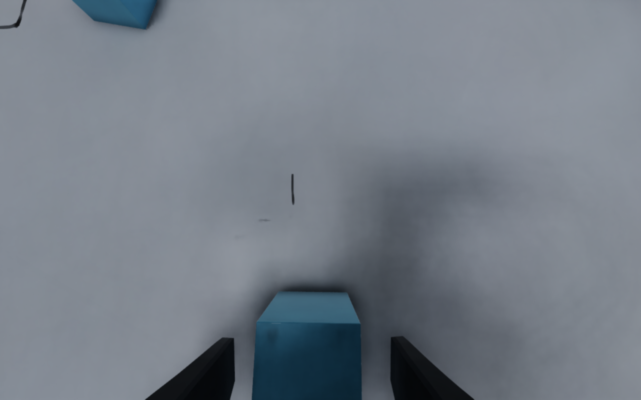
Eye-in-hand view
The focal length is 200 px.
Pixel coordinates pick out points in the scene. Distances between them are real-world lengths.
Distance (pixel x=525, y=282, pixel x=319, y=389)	5.1 inches
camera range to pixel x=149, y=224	4.8 inches
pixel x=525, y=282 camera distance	4.6 inches
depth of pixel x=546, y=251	4.7 inches
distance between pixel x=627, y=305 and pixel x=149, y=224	11.2 inches
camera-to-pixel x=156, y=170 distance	5.0 inches
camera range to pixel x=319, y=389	2.8 inches
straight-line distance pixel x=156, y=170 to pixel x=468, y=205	7.8 inches
